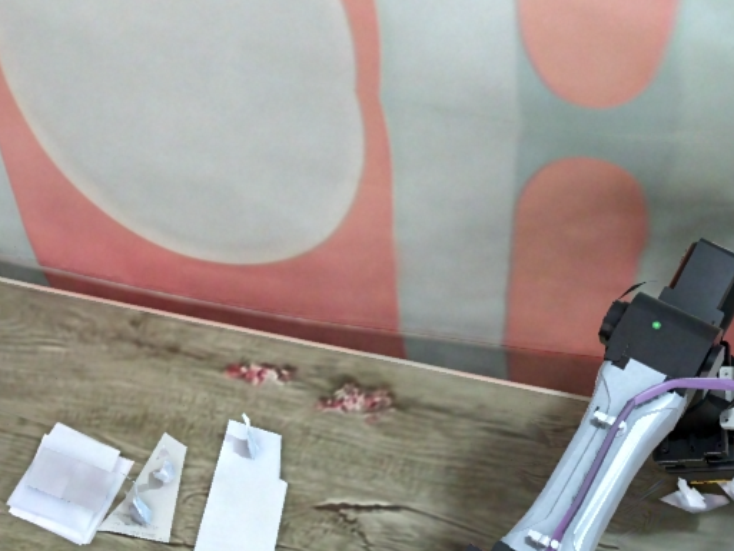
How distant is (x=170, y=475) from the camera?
148.1cm

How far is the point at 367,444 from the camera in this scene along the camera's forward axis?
4.891 ft

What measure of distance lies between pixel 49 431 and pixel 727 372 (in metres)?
0.66

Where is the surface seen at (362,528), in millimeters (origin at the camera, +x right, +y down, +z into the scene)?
(-4, 235, 1453)

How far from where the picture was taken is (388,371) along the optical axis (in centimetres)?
152.3

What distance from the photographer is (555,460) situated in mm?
1466

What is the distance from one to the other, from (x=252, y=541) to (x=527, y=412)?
11.27 inches

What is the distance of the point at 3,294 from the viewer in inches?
63.10

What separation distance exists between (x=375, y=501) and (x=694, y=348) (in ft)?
1.43

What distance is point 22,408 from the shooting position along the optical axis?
5.060 ft

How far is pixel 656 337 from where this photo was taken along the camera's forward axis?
3.728ft

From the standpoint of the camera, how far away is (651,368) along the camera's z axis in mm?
1125

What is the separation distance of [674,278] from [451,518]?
34.8cm

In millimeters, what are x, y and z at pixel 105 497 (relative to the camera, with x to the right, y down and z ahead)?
(-249, 211, 1485)
